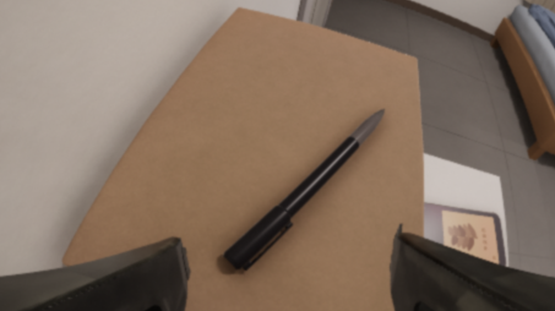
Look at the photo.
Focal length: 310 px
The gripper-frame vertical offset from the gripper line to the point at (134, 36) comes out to 2.5 in up.
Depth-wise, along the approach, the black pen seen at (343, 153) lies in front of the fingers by 4.2 in.
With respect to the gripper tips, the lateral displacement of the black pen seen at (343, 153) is 1.1 in right.
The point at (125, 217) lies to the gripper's left.
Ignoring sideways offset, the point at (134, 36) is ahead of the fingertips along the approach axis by 4.0 in.
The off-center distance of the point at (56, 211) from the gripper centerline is 4.9 in left.
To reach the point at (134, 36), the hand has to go left.
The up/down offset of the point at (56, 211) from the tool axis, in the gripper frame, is 1.0 in down.
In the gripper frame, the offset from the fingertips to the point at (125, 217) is 3.4 in left, 1.1 in down and 2.4 in forward.
